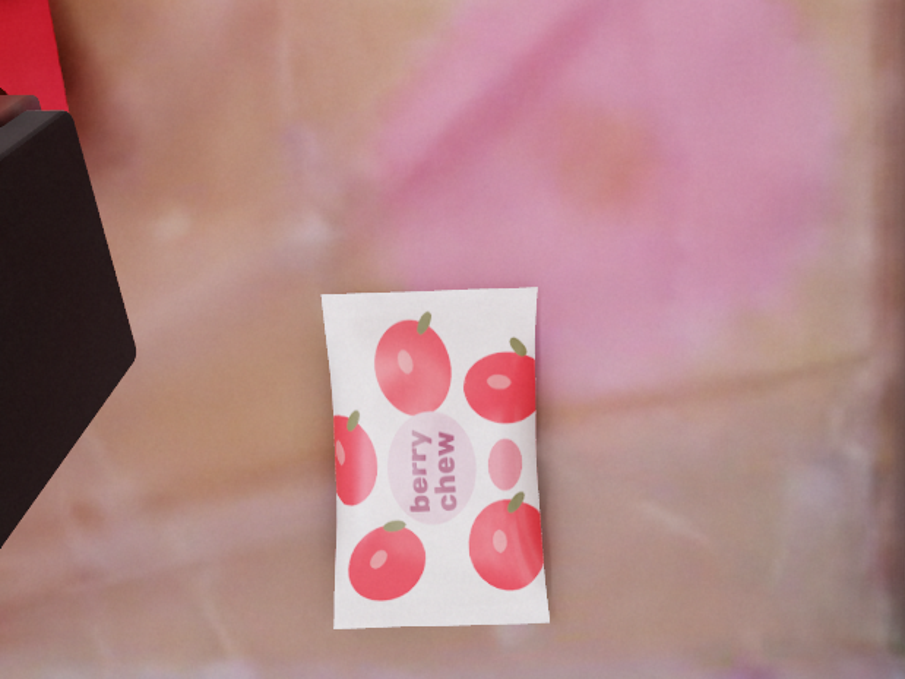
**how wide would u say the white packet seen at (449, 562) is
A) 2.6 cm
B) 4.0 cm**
B

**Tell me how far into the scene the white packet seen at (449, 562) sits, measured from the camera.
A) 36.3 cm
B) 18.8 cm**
B

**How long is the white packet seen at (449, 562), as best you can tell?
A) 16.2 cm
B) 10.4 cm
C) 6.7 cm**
C

